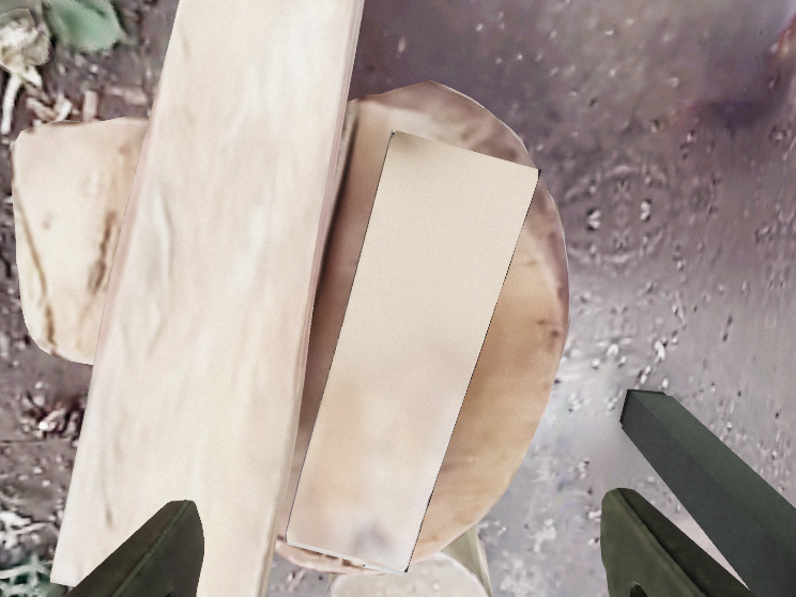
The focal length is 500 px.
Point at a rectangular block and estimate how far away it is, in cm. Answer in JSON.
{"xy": [360, 465], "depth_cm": 19.9}
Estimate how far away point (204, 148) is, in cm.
19.1
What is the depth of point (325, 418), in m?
0.194
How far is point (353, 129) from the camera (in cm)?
21.1
